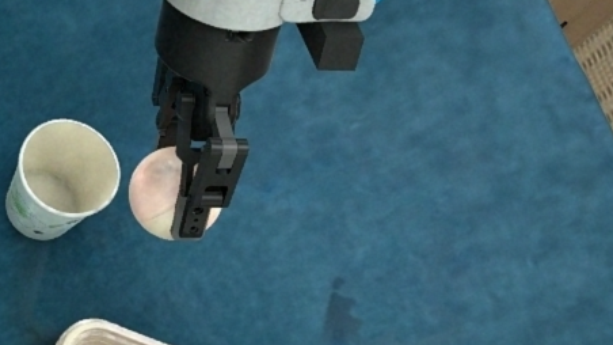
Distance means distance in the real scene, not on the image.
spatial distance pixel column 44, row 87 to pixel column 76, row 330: 21 cm
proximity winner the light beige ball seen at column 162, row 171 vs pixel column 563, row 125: the light beige ball seen at column 162, row 171
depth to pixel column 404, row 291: 163 cm
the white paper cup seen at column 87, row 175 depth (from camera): 153 cm
